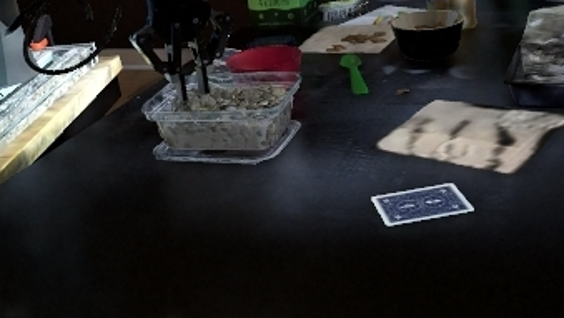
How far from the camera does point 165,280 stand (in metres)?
0.70

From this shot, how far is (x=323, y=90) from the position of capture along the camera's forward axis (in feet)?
3.67

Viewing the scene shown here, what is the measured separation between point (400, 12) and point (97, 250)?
0.88m

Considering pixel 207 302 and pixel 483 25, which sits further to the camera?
pixel 483 25

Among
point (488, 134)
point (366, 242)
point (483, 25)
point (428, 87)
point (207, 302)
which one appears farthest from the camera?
point (483, 25)

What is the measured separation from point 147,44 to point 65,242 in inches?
10.62

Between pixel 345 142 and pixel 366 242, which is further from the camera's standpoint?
pixel 345 142

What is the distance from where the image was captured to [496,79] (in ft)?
3.52

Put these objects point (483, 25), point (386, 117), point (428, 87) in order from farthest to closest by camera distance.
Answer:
1. point (483, 25)
2. point (428, 87)
3. point (386, 117)

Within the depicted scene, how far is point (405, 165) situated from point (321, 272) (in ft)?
0.73

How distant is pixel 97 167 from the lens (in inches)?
37.78

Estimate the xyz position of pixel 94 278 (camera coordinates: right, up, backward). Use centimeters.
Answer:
(-17.7, -11.2, -71.7)

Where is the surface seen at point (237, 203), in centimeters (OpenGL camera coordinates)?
(-4.9, -4.8, -82.1)

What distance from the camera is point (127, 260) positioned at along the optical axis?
0.74 m

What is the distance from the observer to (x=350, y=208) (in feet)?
2.56

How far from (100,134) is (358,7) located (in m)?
0.65

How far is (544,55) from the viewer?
94.3 centimetres

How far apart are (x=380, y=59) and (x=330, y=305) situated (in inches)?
26.15

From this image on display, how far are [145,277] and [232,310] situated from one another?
0.11m

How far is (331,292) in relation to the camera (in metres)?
0.65

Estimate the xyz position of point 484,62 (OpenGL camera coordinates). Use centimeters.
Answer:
(30.7, 14.6, -114.5)

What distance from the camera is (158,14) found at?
0.92 meters

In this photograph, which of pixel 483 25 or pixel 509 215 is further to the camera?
pixel 483 25
